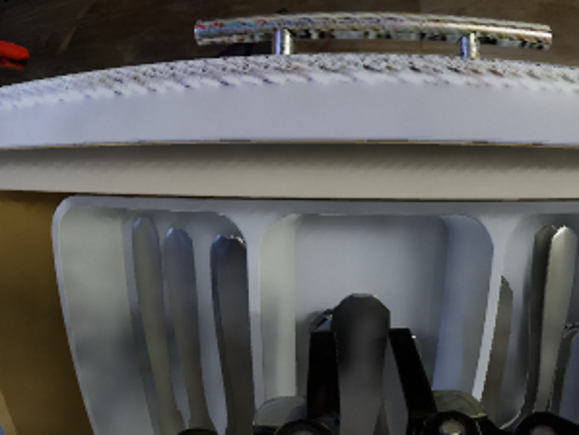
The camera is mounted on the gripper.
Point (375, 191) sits 10.4 cm from the camera.
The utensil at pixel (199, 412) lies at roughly 22.0 cm from the camera.
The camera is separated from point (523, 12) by 77.3 cm.
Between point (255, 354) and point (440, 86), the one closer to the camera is point (440, 86).
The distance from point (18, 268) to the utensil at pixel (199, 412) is 13.3 cm.
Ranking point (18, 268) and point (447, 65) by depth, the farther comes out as point (18, 268).
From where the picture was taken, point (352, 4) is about 84.7 cm away.
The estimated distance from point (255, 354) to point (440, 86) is 12.4 cm.
